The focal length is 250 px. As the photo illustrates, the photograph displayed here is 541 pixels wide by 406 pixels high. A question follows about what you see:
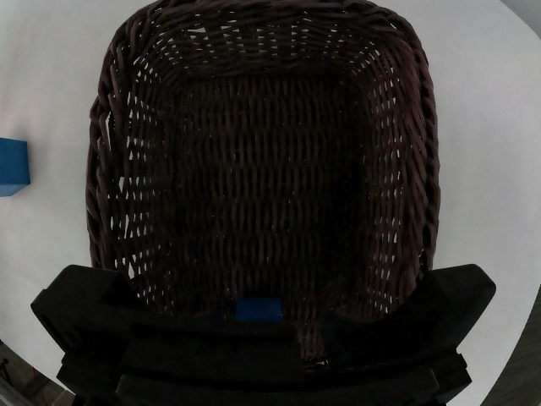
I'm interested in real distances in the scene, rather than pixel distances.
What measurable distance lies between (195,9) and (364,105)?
128 millimetres

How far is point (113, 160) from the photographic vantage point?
0.116 meters

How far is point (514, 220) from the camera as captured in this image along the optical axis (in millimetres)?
190

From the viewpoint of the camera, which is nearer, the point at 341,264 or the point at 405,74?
the point at 405,74

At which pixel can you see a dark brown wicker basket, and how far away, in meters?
(363,24), 0.118 meters

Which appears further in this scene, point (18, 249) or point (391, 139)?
point (18, 249)

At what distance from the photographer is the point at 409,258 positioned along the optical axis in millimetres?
122

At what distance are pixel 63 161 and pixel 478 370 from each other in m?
0.557

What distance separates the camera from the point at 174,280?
0.170 metres

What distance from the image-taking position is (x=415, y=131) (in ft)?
0.386

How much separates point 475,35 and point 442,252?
257 mm

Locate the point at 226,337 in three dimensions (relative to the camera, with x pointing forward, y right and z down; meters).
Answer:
(0.036, -0.007, 0.022)

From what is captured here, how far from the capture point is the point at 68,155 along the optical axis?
17.8 centimetres

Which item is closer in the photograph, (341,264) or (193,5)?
(193,5)

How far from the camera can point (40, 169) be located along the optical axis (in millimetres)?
178

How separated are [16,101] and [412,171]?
0.405 m

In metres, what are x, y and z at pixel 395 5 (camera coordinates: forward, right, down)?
(0.174, 0.126, -0.199)

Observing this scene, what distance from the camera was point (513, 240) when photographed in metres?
0.192
